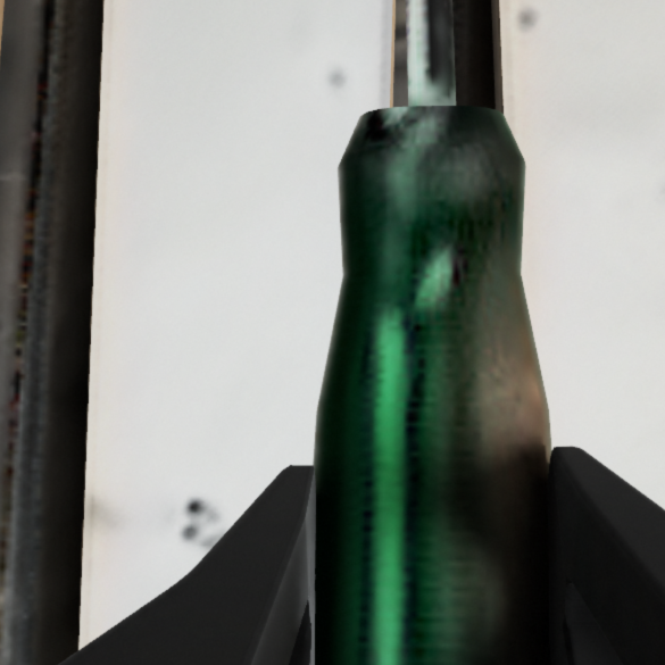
> What's the z-distance of the spot at column 199, row 204 from the camera (centimeters)? Number only.
25.4
> Checking: how far is the spot at column 271, row 5 from my camera right now (centimeters)? Number only.
25.9
> Quick one: depth of the spot at column 607, row 246 (centimeters)? Number only.
24.8
> what depth is the spot at column 197, row 126 at
[centimeters] Number only.
25.7
> Guess how far the spot at column 517, row 246 is from the lens. [centimeters] Number only.
12.7
> Please tell me the depth of the spot at column 606, row 88 as seen from the camera. [centimeters] Number only.
25.2
> How far does the spot at column 605, row 205 lie from the point of view of this shot (centimeters)? Number only.
24.9
